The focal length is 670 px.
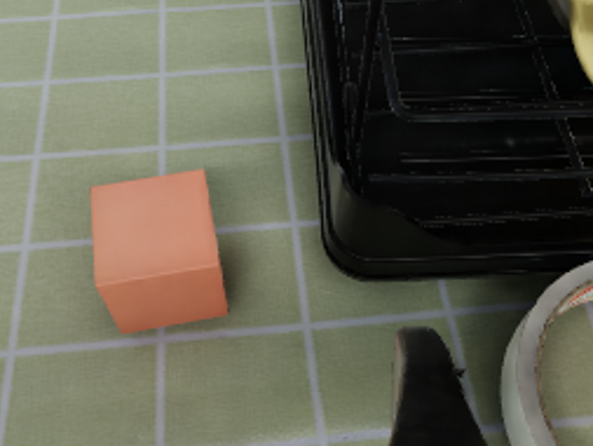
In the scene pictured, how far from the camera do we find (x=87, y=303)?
0.725 feet

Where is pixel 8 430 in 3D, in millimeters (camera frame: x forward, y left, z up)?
(199, 86, -62)

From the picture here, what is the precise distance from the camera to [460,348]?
0.703ft

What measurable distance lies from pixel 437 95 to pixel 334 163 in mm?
62

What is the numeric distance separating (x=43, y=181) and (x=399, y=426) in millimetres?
200

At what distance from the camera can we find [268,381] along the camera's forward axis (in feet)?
0.681

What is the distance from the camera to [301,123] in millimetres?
263

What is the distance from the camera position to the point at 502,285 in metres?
0.226

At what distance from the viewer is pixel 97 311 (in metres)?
0.220

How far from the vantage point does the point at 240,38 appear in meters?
0.288

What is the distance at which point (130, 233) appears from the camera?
0.195m

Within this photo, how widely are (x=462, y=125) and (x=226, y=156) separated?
90 millimetres

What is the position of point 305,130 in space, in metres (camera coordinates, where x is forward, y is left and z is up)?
(0.261, -0.004, 0.036)

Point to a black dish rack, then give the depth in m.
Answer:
(526, 151), 0.241 m
